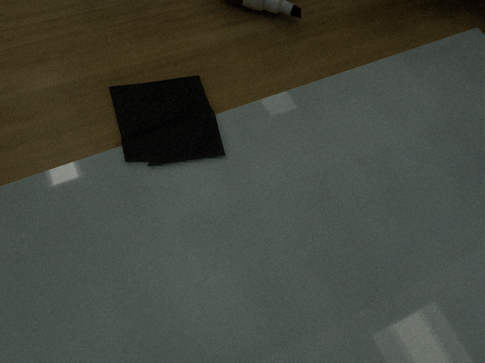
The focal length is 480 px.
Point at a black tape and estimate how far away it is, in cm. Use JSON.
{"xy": [161, 110], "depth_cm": 24.8}
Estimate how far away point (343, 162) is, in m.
0.248
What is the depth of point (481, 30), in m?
0.316
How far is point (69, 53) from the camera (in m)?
0.258
